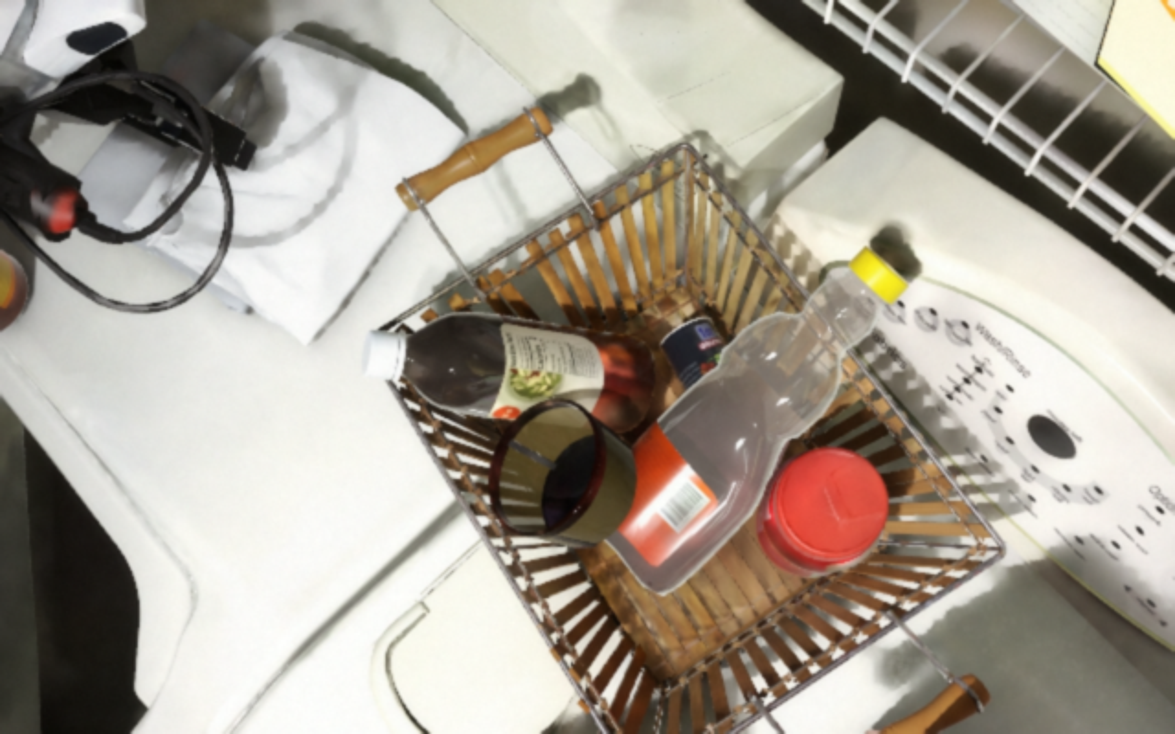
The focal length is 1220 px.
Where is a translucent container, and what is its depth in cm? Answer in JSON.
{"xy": [557, 439], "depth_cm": 80.0}
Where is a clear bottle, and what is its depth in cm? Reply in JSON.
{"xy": [790, 373], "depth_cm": 71.9}
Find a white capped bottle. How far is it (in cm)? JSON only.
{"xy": [485, 380], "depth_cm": 75.6}
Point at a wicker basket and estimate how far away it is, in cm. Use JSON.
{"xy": [661, 633], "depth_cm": 79.7}
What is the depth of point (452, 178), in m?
0.786
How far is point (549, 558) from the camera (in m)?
0.787
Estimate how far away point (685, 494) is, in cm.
74.8
